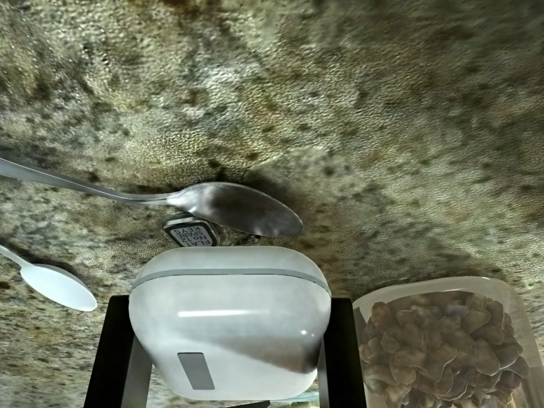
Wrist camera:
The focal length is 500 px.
- distance between the silver spoon @ (210, 203) and the white plastic spoon @ (62, 280): 0.13 m
- viewer distance to the small white case @ (193, 297): 0.10 m
- camera-to-silver spoon @ (210, 203) distance: 0.24 m
- lens-to-white plastic spoon @ (62, 280) distance: 0.31 m
- the spot at pixel (0, 302) observed depth: 0.34 m
- point-to-point distance the small white case @ (193, 297)–the spot at pixel (298, 328): 0.02 m
- line length the spot at pixel (241, 258) to the spot at pixel (391, 207): 0.16 m
- Euclidean the spot at pixel (244, 326)–the spot at pixel (52, 139): 0.15 m
